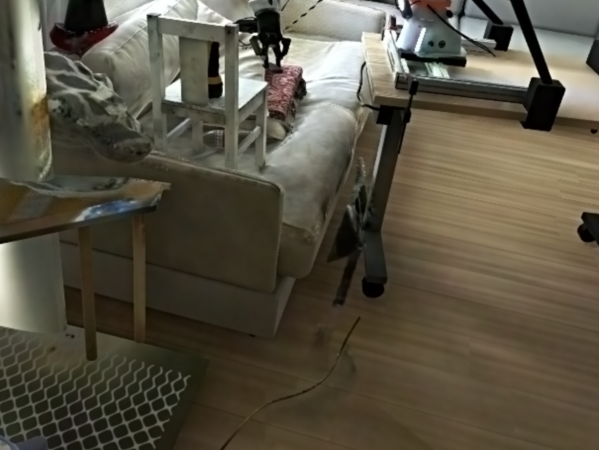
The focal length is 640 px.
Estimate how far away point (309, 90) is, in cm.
279.6
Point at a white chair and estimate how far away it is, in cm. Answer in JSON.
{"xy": [182, 97], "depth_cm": 186.2}
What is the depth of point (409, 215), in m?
2.74
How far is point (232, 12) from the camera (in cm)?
293.8
